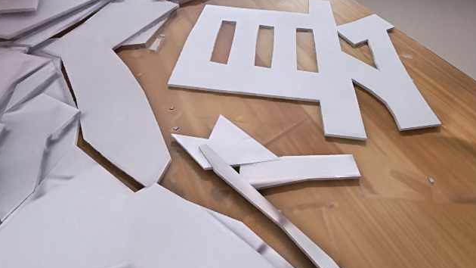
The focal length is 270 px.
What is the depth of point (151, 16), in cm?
32.3
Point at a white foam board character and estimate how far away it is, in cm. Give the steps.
Pixel: (331, 81)
Edges: (194, 25), (423, 98)
Span in pixels = sqrt((423 - 194)^2 + (98 - 25)^2) = 240 px
Real span ≈ 26.6 cm
Distance = focal length * real span / span in pixels = 270 * 26.6 / 240 = 29.9 cm
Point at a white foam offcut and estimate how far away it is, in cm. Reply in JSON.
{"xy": [137, 153], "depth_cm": 19.8}
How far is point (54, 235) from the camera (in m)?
0.15
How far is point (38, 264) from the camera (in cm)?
14.0
